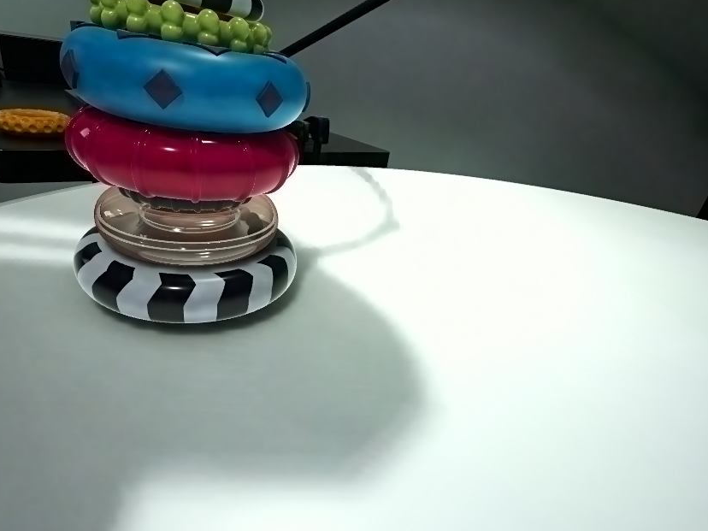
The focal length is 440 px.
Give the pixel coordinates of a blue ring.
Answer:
(277, 99)

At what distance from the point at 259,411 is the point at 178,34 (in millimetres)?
131

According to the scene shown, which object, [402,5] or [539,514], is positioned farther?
[402,5]

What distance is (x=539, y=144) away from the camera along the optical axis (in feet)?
5.571

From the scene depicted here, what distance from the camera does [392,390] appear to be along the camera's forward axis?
0.174 metres

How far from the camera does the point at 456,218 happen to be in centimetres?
41.9

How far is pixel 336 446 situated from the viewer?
0.467ft

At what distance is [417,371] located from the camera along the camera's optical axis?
18.9cm

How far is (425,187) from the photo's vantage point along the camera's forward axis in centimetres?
51.8

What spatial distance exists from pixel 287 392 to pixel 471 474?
0.069 meters

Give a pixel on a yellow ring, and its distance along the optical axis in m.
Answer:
(57, 126), 0.536 m

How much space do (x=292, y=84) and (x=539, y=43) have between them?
169.0 cm

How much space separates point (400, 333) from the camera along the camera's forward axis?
0.216m

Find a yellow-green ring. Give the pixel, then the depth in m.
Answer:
[113,1], 0.148 m

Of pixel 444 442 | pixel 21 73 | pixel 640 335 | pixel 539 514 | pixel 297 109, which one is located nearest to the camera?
pixel 539 514

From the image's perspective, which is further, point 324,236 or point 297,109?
point 324,236

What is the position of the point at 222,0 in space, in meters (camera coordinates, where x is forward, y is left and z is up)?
(0.154, 0.046, 0.090)

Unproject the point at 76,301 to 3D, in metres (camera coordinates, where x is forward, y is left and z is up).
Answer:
(0.192, 0.128, -0.017)

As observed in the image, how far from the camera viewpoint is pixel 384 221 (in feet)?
1.240

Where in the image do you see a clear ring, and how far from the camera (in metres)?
(123, 226), 0.172 metres

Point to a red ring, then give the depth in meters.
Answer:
(256, 168), 0.169 meters

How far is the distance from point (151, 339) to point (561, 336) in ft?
0.666
